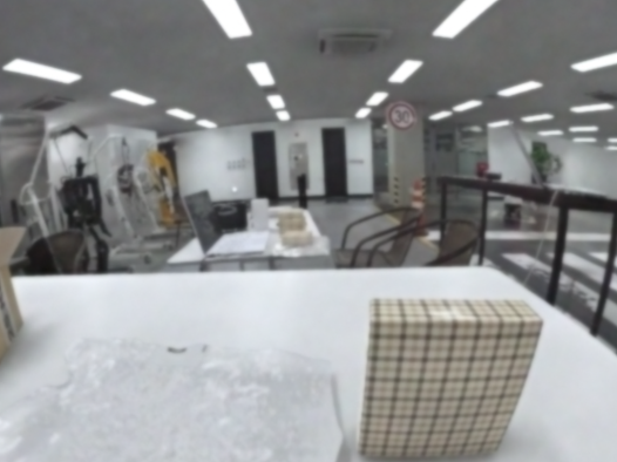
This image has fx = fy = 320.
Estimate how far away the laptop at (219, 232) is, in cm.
116.4
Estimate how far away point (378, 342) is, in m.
0.16
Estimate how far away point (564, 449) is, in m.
0.14
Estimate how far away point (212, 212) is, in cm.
140.8
